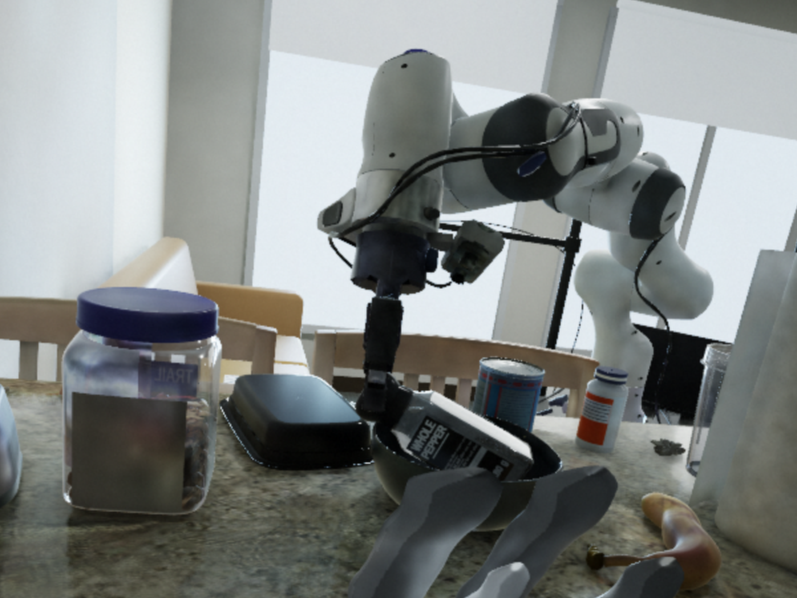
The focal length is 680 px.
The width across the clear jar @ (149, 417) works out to 12.2 centimeters.
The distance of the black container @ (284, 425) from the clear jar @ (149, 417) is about 18.4 centimeters.
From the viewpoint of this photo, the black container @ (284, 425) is 70.3 centimeters away.
